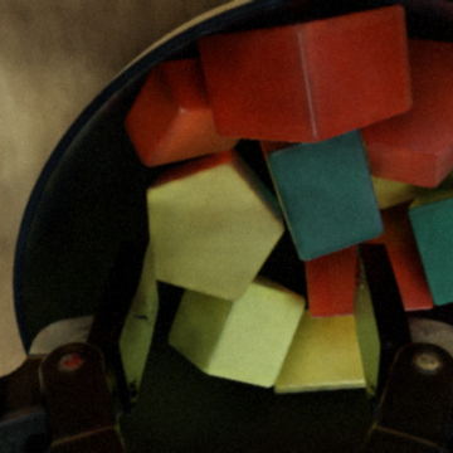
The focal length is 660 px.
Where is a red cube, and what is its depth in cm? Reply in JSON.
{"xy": [298, 87], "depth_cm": 14.6}
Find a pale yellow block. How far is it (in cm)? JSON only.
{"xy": [258, 354], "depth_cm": 22.4}
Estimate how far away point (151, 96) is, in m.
0.177
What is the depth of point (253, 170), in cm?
22.7
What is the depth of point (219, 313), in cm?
21.8
